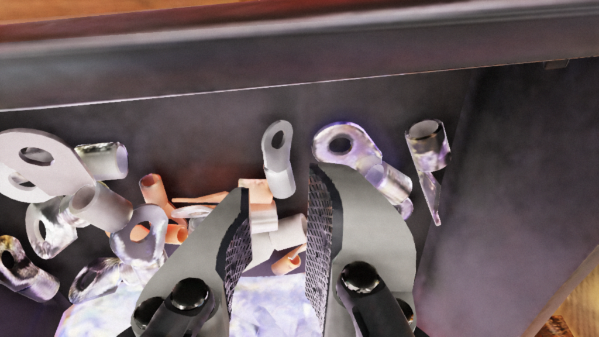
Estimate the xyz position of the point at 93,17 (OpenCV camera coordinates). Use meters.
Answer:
(-0.032, -0.024, 0.060)

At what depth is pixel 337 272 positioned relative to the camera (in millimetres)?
89

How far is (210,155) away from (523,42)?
0.377ft

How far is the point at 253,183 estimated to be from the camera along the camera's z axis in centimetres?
15.2

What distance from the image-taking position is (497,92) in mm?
124

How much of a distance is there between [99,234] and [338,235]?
0.14m

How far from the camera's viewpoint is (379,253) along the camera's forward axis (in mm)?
89

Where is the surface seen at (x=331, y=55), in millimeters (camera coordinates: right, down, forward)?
(5, -17, 59)

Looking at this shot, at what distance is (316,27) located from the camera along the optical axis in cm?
5.6

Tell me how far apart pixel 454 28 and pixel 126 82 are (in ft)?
0.17

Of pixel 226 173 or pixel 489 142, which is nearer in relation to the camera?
pixel 489 142

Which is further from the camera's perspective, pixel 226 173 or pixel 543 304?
pixel 226 173

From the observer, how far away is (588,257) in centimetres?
10.5

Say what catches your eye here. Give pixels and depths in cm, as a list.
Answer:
- large silver terminal [422,143]: 13.2 cm
- silver ring terminal [278,164]: 13.8 cm
- copper terminal [291,257]: 17.8 cm

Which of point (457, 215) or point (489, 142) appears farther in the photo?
point (457, 215)

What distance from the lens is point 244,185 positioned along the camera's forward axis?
151 mm

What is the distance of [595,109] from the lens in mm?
93
